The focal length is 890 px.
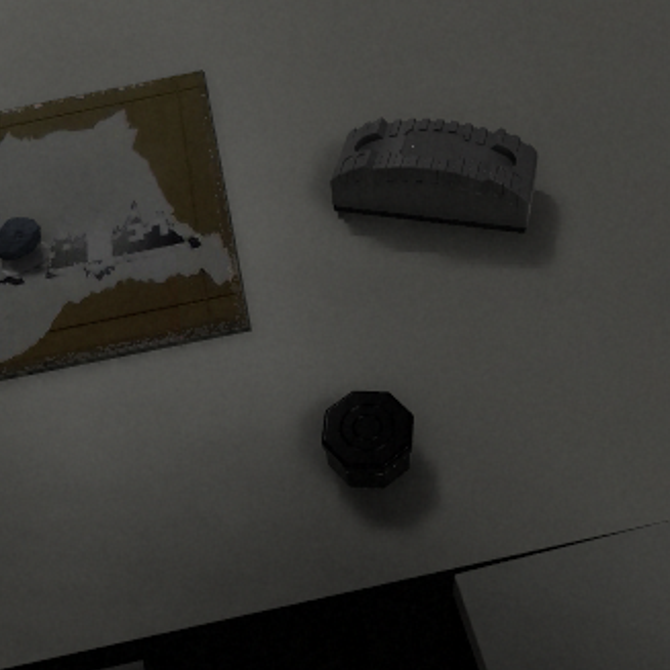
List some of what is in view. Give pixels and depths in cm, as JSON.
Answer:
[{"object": "black octagonal container", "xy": [357, 451], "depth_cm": 49.6}, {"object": "brown board", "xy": [117, 230], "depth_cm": 65.5}, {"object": "grey arched block", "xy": [462, 191], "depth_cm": 60.6}]

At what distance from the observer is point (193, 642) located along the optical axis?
0.486 m

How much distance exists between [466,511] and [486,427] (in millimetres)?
56

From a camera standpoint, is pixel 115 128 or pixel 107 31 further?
pixel 107 31

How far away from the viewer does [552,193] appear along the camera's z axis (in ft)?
2.121

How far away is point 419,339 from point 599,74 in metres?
0.305

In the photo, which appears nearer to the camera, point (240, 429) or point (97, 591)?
point (97, 591)

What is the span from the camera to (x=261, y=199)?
668mm

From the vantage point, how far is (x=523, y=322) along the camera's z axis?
57.7cm

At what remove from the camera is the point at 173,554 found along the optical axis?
49.6 centimetres

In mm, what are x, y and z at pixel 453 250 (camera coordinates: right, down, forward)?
(82, -58, 620)

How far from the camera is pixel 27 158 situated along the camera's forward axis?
2.348ft

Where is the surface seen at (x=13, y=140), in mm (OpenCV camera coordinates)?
(-269, -163, 732)

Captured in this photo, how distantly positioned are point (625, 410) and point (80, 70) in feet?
1.822

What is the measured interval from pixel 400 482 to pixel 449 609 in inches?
30.54

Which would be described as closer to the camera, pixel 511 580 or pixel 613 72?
pixel 511 580

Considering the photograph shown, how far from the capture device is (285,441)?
53.6cm

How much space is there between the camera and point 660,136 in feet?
2.212
